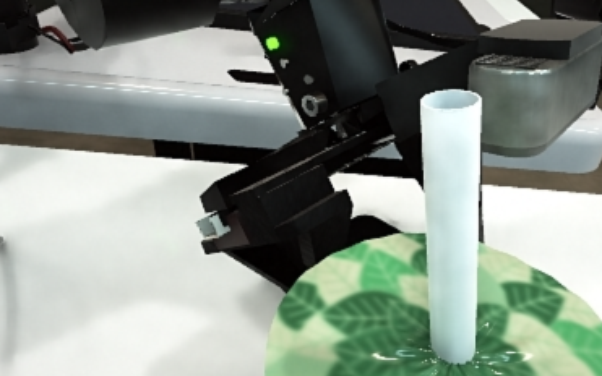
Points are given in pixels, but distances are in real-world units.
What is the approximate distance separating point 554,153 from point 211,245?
0.425 metres

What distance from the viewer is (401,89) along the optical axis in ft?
0.575

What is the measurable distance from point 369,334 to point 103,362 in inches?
5.95

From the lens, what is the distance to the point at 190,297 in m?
0.256

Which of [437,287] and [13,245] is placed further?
[13,245]

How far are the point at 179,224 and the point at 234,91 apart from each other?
220 millimetres

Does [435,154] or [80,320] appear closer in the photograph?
[435,154]

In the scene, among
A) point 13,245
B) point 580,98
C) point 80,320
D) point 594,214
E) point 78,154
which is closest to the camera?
point 580,98

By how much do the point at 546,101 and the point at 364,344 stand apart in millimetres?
82

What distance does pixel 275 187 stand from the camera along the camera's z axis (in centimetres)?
15.4

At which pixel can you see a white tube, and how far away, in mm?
(453, 166), 87 mm

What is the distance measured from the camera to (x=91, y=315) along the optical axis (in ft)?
0.808

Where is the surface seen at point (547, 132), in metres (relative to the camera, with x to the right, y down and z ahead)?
(0.071, -0.016, 0.128)

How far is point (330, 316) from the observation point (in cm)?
12.4

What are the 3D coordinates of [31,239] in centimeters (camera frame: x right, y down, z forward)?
(-14.6, 2.9, 29.2)

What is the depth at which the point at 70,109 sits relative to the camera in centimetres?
50.5

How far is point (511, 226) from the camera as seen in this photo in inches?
12.17

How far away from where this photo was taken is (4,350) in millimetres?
230
